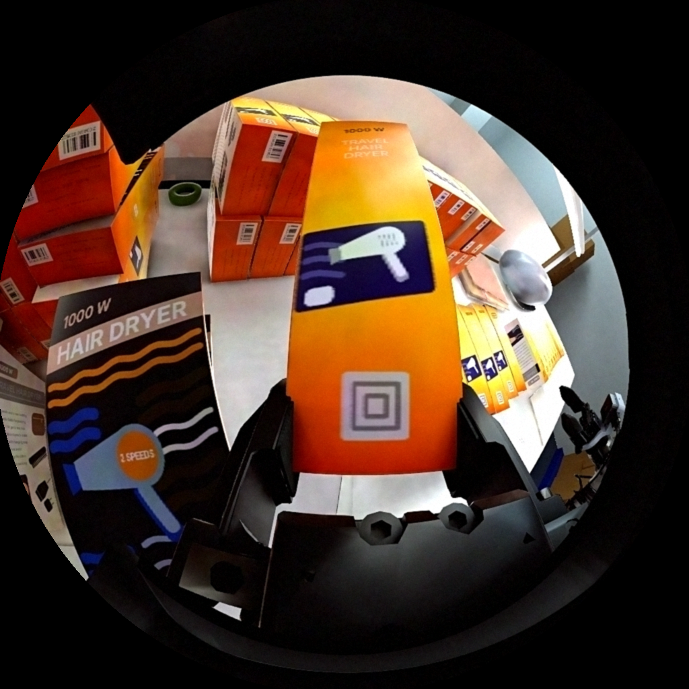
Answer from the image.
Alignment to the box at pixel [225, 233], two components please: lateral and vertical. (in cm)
15.2 centimeters to the left, then 7.1 centimeters up

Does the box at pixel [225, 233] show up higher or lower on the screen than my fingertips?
higher

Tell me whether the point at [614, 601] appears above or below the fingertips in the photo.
below

